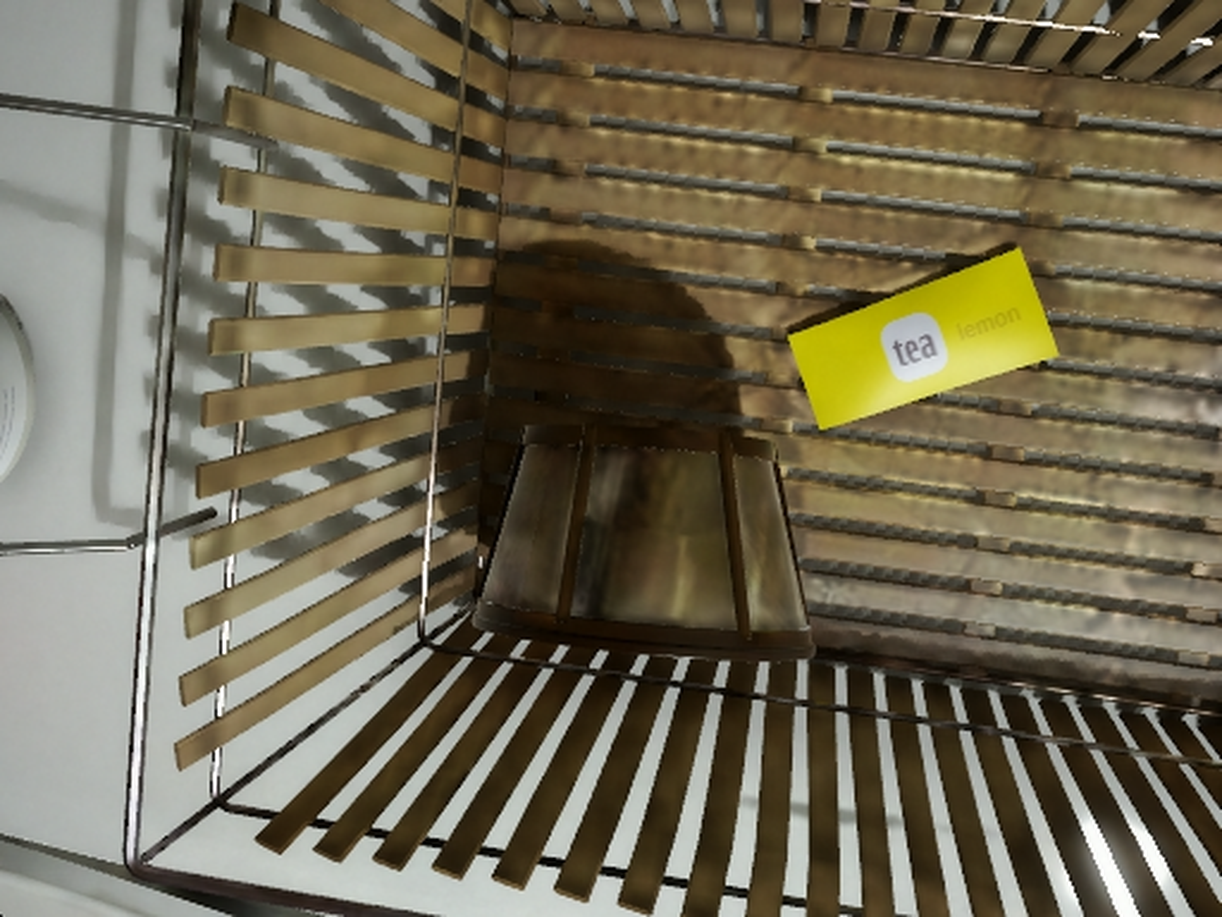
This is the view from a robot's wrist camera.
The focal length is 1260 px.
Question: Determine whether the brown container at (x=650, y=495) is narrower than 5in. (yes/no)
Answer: yes

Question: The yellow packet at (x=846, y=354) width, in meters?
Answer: 0.03m

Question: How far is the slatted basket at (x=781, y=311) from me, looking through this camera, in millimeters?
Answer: 343mm

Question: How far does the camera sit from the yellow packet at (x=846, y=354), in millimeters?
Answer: 339mm

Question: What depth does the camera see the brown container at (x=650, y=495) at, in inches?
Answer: 11in

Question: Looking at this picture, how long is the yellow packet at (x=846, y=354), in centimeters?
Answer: 6cm

